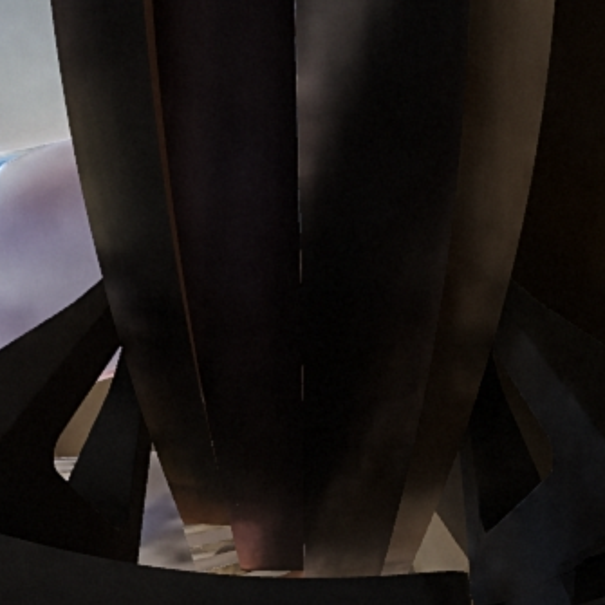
The point at (567,112) — depth?
[A] 9.3 cm [B] 18.9 cm [C] 78.6 cm [D] 38.6 cm
[A]
The point at (353,253) — depth?
[A] 13.4 cm [B] 9.3 cm [C] 6.5 cm [D] 4.5 cm
[C]
The point at (405,450) — depth?
[A] 48.1 cm [B] 8.9 cm [C] 27.4 cm [D] 15.6 cm
[B]
The point at (546,349) — depth?
[A] 13.3 cm [B] 25.2 cm [C] 7.0 cm [D] 3.7 cm
[C]
The point at (376,513) — depth?
[A] 6.5 cm [B] 10.2 cm
[B]
The point at (481,353) — depth?
[A] 17.0 cm [B] 33.4 cm [C] 8.7 cm
[C]
